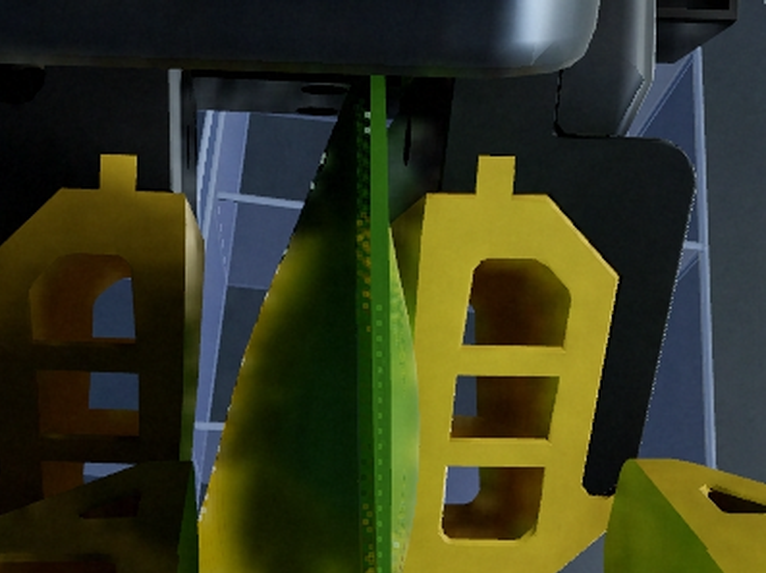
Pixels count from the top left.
How far in front of the tool tip does the point at x=145, y=93 sit along the gripper's pointing direction, ignoring sideways offset? [m] Just the number. 0.027
Estimate the left/right move needed to align the gripper with the point at x=145, y=93. [m] Just the number. Positive means right. -0.025
Is the arm lined up on the point at x=695, y=14, give or take 0.03 metres? (yes/no) no
How far must the end effector move forward until its tips are level with the point at x=695, y=14? [m] Just the number. 0.052
